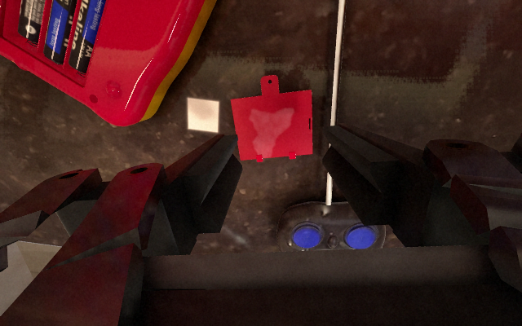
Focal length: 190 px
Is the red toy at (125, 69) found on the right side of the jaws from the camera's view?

nope

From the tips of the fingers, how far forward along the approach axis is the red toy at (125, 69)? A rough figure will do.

0.01 metres

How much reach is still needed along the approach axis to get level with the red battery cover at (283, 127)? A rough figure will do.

0.04 metres

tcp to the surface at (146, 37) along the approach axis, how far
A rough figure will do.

0.01 metres

